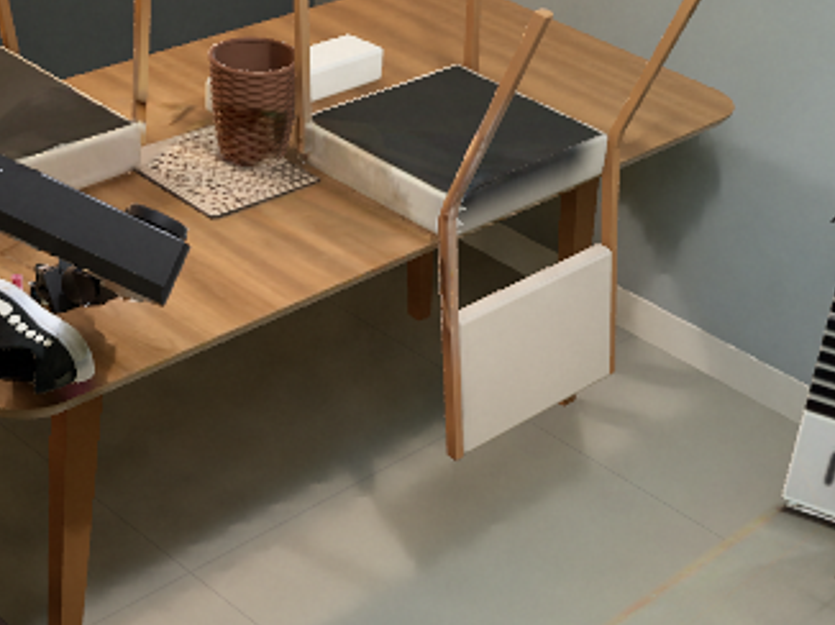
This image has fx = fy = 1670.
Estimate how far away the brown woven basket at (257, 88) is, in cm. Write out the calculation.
Actual size ≈ 23.8 cm
Edges: (251, 35), (251, 166)
Apparent size = 166 − 35 = 131 px
Distance = focal length × actual size / apparent size = 1670 × 23.8 / 131 = 303.4 cm
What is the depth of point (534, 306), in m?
3.04
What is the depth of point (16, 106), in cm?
294.1
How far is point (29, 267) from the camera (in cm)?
268.2
